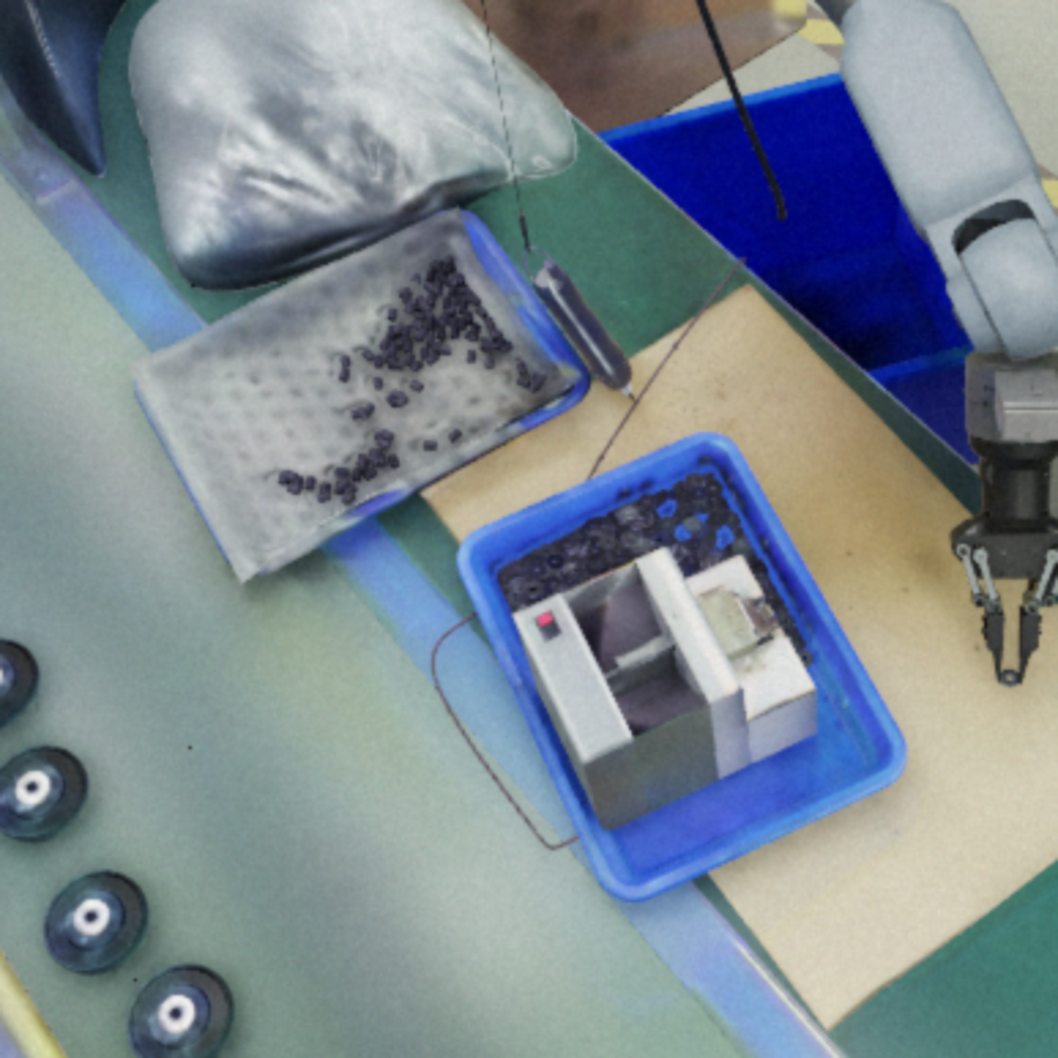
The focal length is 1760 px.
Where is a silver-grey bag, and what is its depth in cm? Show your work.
Position in the image: (280, 157)
Edge pixels: (150, 159), (499, 43)
Apparent span = √((499 - 150)² + (159 - 43)²) = 368 px
Physical span ≈ 34.6 cm
Distance = focal length · physical span / apparent span = 1760 · 34.6 / 368 = 165.5 cm
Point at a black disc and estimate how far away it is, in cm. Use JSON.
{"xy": [159, 1034], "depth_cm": 124.5}
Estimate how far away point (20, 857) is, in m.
1.335
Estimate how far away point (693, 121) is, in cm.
224.1
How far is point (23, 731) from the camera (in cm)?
138.7
